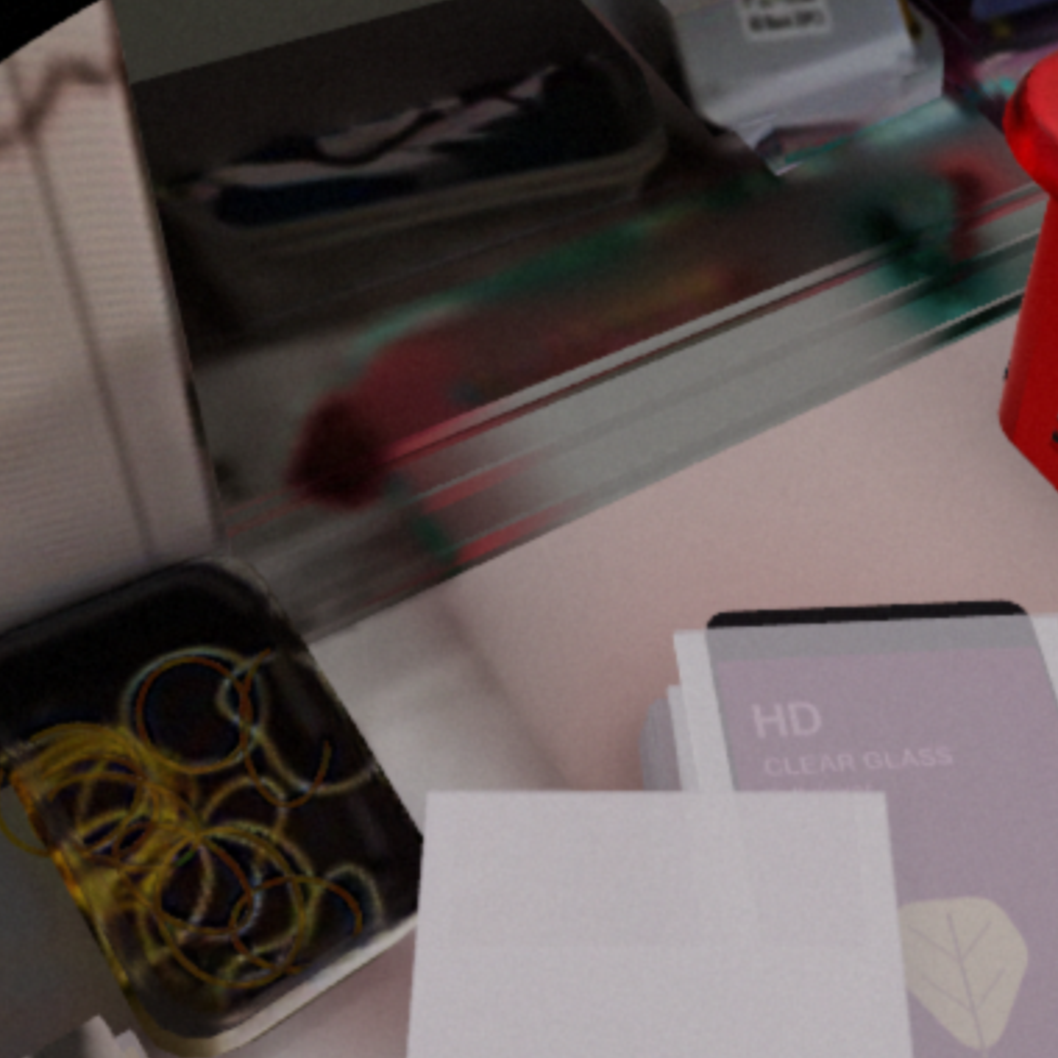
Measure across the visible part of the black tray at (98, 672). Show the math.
True size: about 6.1 cm
Opposite edges: (60, 873), (350, 717)
Size in pixels = sqrt((350 - 60)^2 + (873 - 717)^2) = 329 px
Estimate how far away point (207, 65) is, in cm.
37.3
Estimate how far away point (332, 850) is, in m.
0.26
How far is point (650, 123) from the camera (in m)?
0.40
